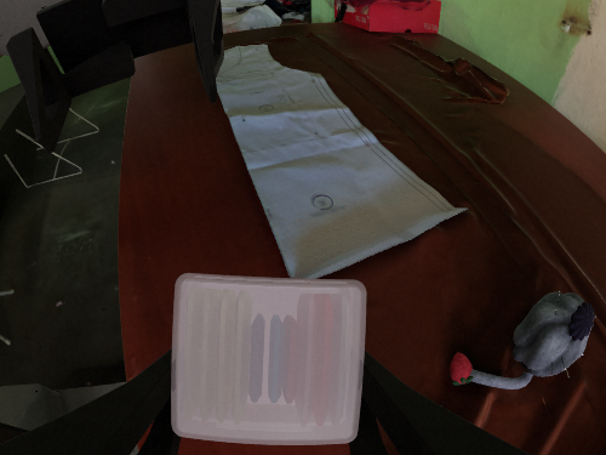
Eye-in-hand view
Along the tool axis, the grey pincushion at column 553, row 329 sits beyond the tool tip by 6.0cm.
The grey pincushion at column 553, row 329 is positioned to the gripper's right.
